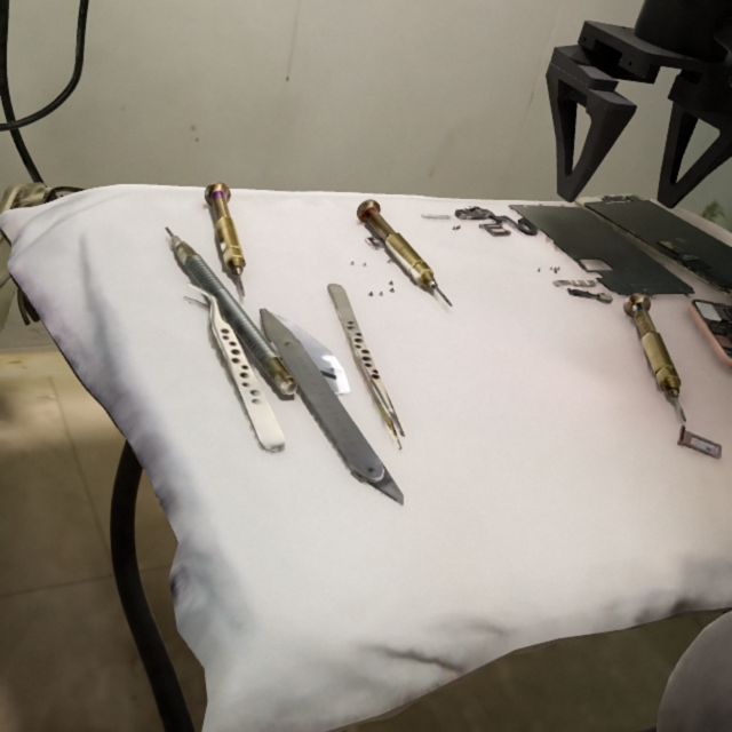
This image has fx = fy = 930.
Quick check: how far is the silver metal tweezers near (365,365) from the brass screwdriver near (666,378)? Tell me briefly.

I'd say 6.3 inches.

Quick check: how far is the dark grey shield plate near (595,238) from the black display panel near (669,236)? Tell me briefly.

I'd say 2.7 inches.

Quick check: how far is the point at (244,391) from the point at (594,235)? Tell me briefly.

I'd say 13.7 inches.

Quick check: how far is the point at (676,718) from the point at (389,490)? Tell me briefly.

I'd say 5.1 inches.

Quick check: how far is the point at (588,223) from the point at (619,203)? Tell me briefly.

I'd say 2.5 inches.

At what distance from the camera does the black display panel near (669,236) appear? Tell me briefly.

It's roughly 26.5 inches from the lens.

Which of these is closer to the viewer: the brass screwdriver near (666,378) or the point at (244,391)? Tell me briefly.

The point at (244,391), I think.

